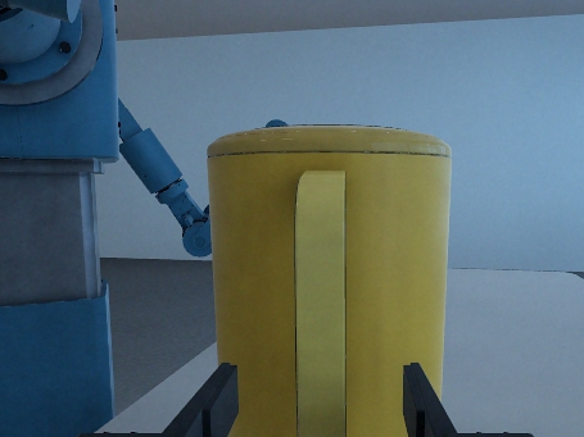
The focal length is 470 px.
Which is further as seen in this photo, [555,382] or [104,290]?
[104,290]

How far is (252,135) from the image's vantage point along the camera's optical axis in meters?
0.239

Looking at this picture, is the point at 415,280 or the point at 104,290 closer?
the point at 415,280

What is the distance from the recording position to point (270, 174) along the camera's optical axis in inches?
9.04

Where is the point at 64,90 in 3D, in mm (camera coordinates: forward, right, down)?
(512, -226, -129)

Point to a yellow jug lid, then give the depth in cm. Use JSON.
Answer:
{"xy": [297, 136], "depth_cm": 22.5}

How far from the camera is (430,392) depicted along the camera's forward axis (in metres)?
0.169

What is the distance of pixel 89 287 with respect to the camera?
63.9 cm

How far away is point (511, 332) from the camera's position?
28.00 inches

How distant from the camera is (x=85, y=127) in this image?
0.580 meters

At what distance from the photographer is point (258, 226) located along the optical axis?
0.774ft

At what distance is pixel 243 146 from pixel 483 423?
383 mm

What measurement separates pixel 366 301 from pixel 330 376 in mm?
55

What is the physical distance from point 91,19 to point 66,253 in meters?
0.282

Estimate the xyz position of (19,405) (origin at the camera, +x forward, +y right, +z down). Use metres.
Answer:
(0.614, -0.330, 0.231)

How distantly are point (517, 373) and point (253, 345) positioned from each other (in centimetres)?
45.4

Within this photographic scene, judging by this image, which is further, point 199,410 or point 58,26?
point 58,26

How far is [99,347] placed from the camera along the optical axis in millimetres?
639
